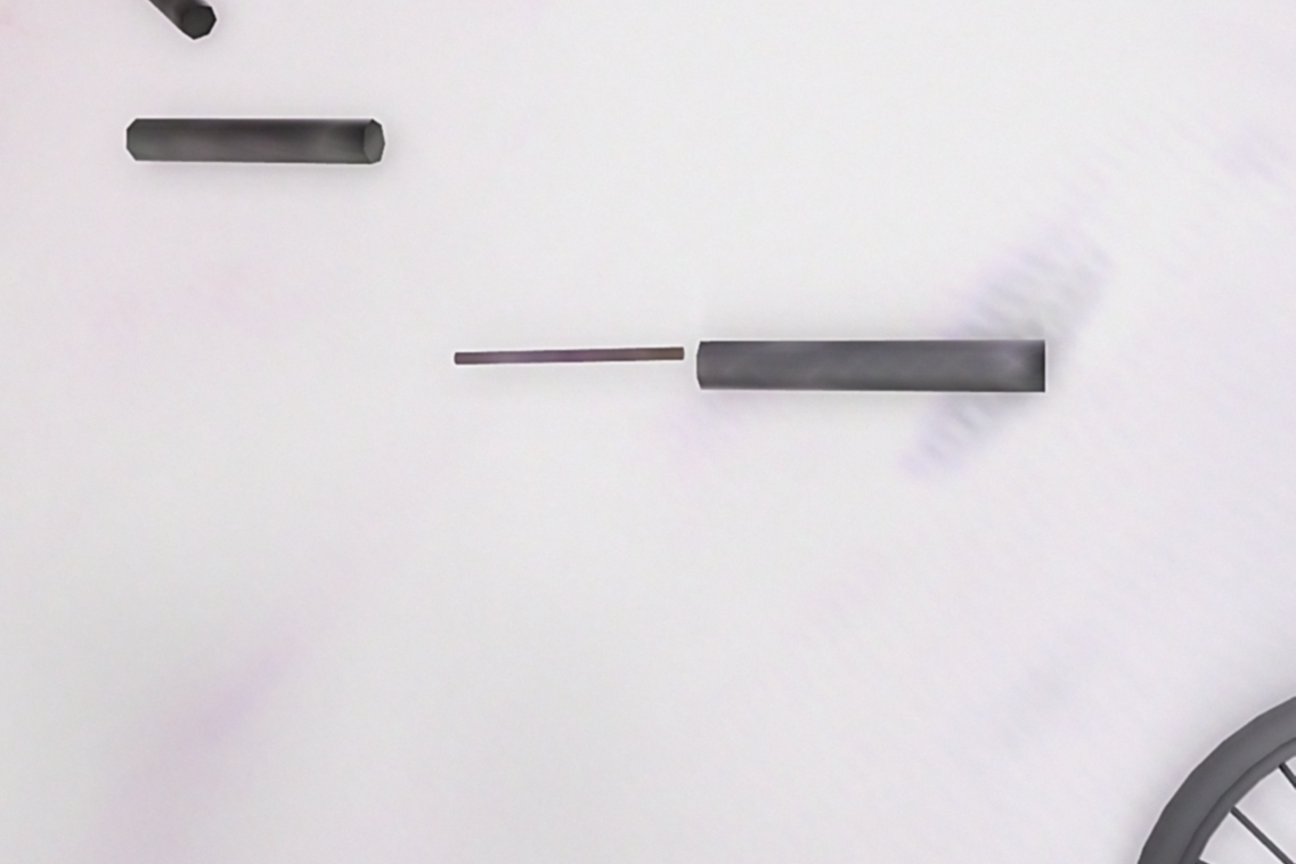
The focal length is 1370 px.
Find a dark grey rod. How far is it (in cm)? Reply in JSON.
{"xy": [1011, 355], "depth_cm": 15.6}
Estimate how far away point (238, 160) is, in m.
0.207
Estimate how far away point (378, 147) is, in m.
0.201
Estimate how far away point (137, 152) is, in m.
0.212
